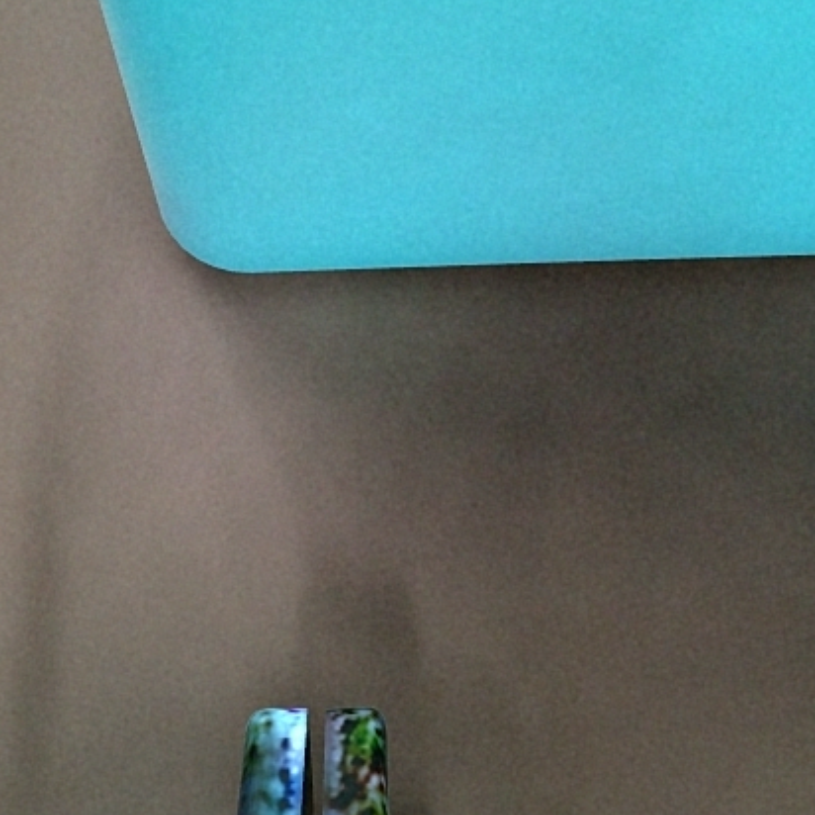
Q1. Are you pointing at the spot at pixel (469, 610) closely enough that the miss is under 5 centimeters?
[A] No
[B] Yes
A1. [B] Yes

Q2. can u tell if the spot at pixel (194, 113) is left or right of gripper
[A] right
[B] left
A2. [B] left

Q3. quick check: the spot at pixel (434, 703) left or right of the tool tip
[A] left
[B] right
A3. [B] right

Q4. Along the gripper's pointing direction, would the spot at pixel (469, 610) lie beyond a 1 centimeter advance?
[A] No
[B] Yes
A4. [B] Yes

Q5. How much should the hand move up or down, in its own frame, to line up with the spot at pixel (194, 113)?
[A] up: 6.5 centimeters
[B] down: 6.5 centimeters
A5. [A] up: 6.5 centimeters

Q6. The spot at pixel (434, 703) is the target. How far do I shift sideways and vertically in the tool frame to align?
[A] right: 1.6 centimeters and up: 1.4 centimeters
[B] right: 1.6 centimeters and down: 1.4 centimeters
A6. [B] right: 1.6 centimeters and down: 1.4 centimeters

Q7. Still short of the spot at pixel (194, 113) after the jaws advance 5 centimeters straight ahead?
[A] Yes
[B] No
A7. [B] No

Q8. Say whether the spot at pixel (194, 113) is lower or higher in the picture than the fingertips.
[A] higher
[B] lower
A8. [A] higher

